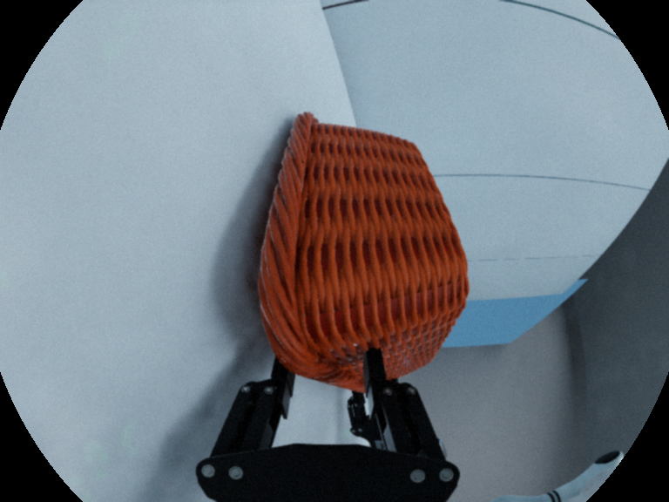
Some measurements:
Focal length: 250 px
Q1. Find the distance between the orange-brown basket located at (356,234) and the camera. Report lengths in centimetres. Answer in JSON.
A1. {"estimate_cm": 10.7}

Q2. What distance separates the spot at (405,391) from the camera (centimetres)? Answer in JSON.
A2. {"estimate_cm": 9.0}

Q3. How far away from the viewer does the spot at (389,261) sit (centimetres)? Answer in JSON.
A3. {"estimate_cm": 10.0}

